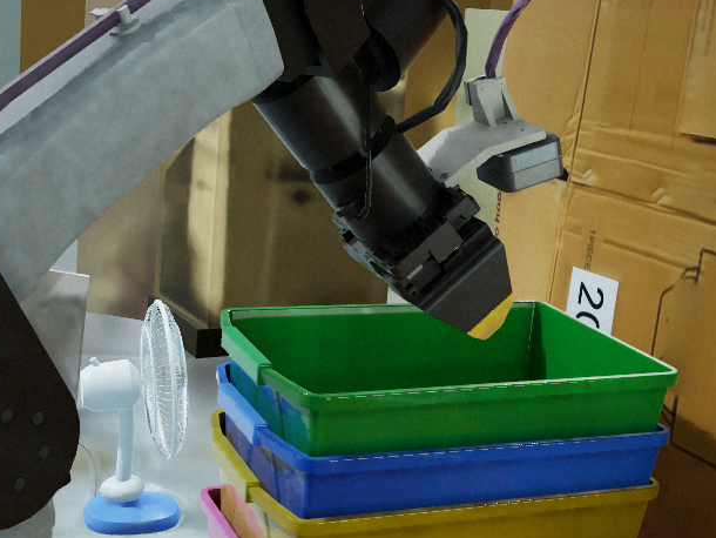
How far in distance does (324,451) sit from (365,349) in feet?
0.757

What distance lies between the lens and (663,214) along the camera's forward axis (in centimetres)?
100.6

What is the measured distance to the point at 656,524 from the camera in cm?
100.7

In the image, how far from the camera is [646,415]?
888 millimetres

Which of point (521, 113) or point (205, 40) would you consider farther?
point (521, 113)

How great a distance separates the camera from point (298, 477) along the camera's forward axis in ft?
2.610

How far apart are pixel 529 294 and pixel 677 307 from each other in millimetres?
252

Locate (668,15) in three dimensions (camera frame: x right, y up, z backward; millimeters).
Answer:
(278, 227, -1009)

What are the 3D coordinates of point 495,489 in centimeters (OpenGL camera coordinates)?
(10.2, -16.3, -84.7)

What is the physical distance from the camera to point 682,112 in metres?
0.985

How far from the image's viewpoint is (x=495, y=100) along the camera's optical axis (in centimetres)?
67.8

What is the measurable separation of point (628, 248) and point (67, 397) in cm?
69.6

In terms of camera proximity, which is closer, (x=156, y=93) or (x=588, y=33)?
(x=156, y=93)

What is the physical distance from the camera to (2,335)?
432mm

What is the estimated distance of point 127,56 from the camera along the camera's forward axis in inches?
19.14

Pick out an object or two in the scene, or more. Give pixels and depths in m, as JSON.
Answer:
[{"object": "blue plastic bin", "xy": [474, 469], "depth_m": 0.834}, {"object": "yellow plastic bin", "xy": [507, 535], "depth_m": 0.862}]

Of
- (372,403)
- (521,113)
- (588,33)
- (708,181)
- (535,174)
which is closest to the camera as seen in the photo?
(535,174)

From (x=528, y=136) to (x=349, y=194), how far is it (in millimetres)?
110
